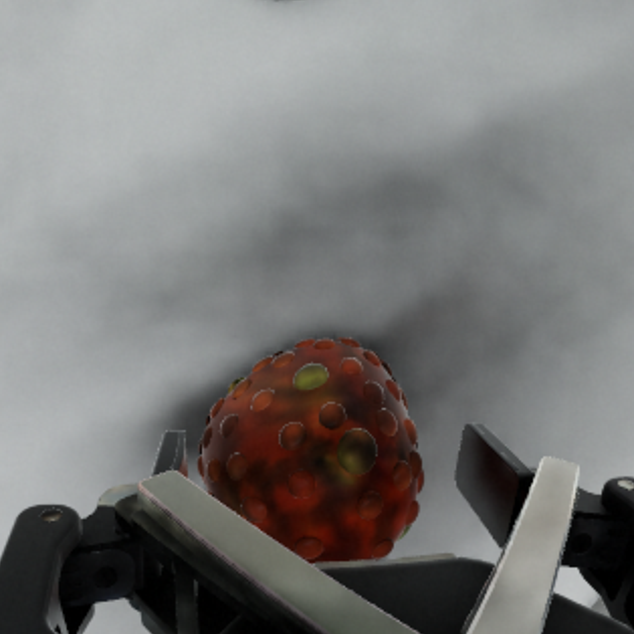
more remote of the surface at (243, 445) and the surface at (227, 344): The surface at (227, 344).
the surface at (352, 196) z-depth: 0.172 m.
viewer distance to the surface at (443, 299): 0.185 m.
